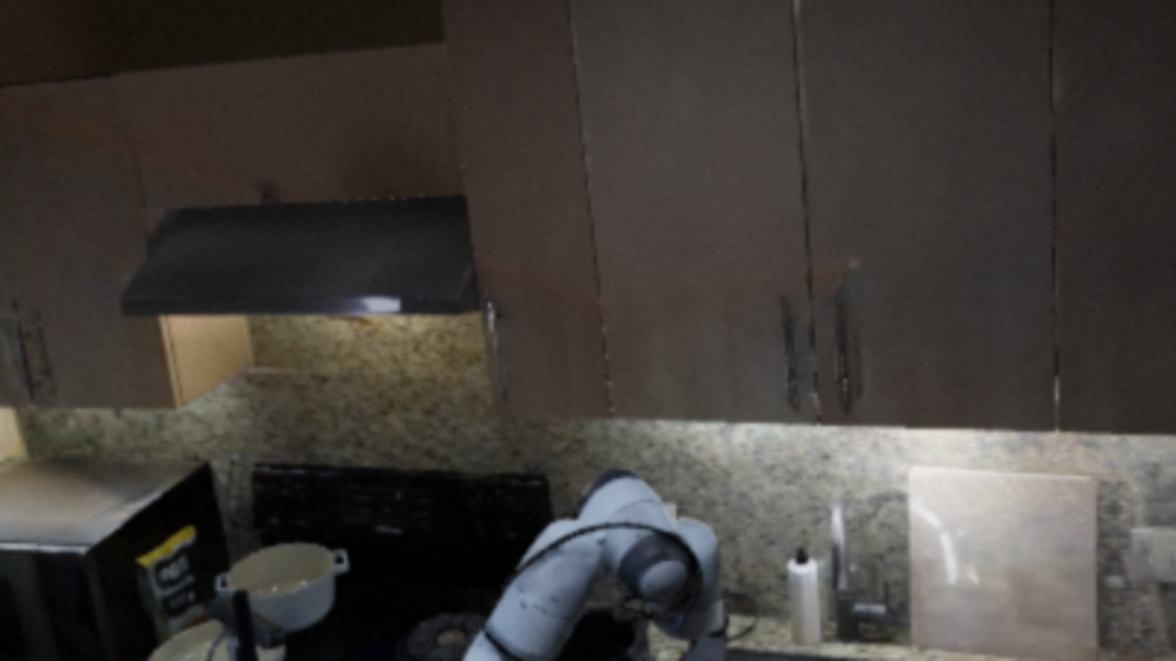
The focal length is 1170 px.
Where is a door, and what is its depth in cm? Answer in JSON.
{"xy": [712, 242], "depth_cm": 211.5}
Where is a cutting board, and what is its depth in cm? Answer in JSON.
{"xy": [1012, 533], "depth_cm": 232.5}
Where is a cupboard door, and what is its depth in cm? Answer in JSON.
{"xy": [77, 218], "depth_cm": 257.5}
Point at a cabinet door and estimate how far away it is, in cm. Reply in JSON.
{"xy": [533, 183], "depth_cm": 220.5}
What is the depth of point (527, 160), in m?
2.197
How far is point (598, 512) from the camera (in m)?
1.656
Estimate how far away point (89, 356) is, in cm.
266.0
